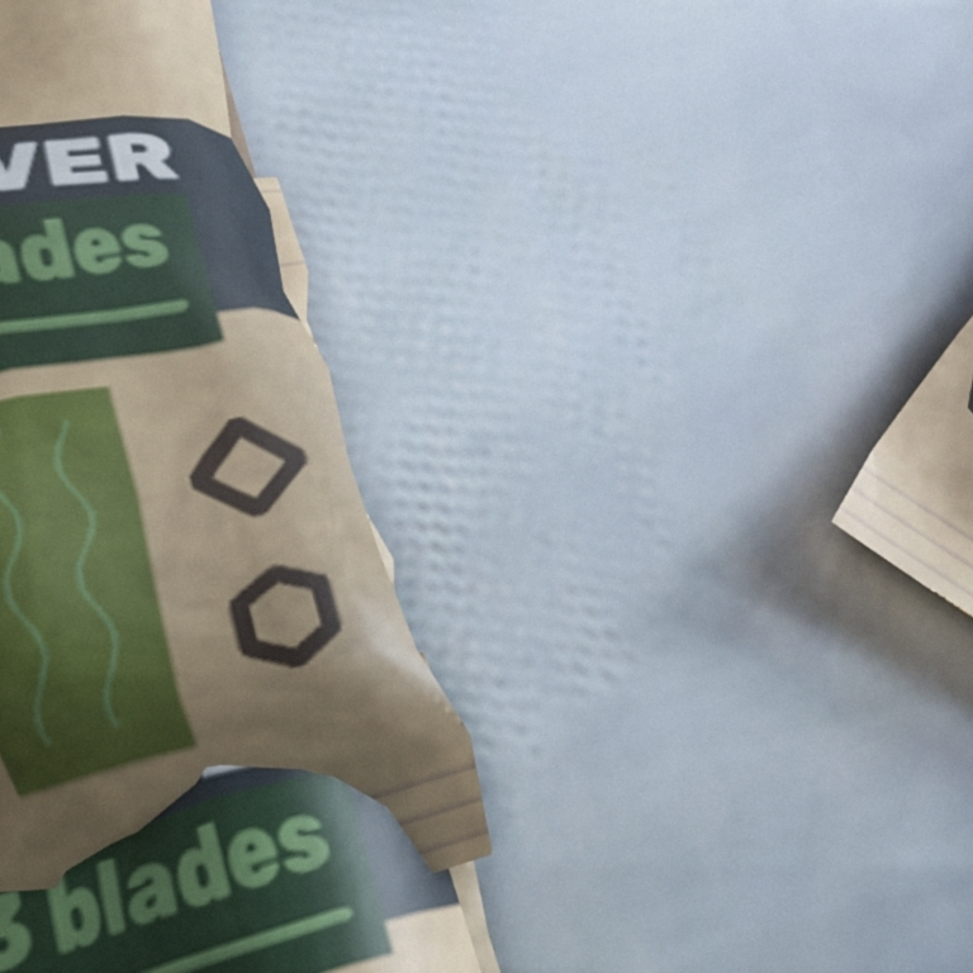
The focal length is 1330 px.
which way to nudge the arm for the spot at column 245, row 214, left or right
left
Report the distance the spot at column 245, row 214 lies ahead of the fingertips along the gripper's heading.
5.6 cm
